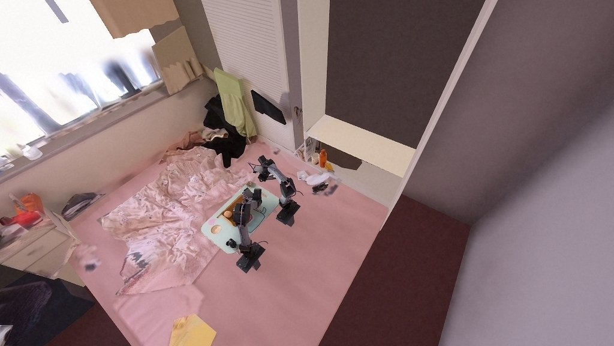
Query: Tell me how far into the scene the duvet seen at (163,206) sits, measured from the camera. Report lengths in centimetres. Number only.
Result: 216
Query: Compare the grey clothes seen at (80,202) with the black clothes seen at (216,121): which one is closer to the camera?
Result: grey clothes
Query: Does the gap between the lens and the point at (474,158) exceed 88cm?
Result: Yep
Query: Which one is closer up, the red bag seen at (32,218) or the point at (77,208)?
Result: red bag seen at (32,218)
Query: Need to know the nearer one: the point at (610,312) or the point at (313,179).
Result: point at (610,312)
